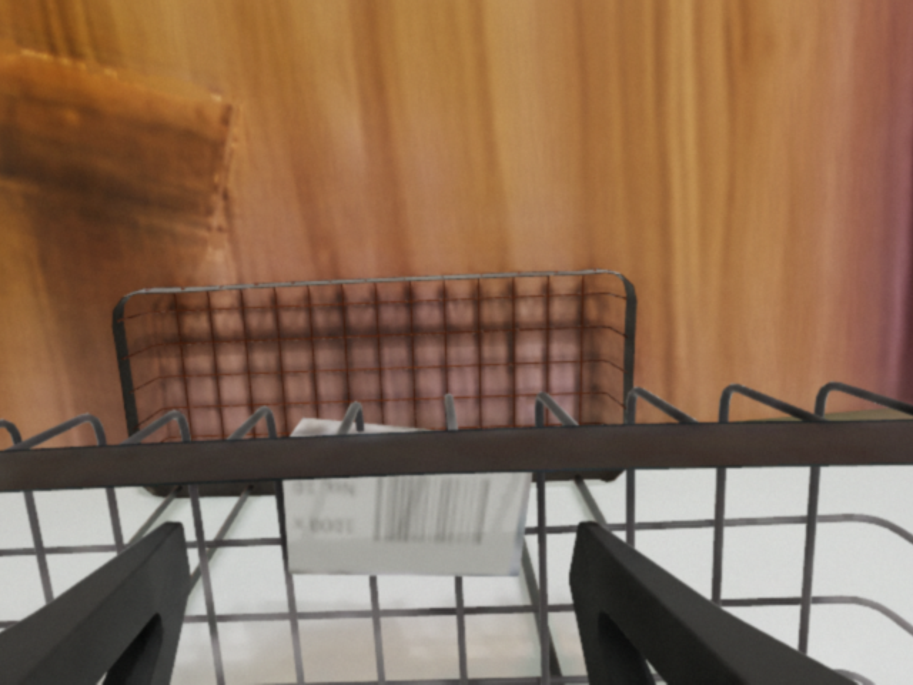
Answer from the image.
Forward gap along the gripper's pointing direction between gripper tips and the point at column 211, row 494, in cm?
Roughly 22.5 cm.
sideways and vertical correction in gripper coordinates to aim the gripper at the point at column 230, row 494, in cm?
The sideways and vertical offset from the gripper's axis to the point at column 230, row 494 is 9.2 cm to the left and 16.4 cm down.
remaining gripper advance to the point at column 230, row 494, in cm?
Approximately 22.4 cm.
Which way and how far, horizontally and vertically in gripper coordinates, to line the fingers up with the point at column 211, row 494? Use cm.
Aligning the claw with the point at column 211, row 494 in gripper coordinates takes 10.3 cm to the left and 16.4 cm down.
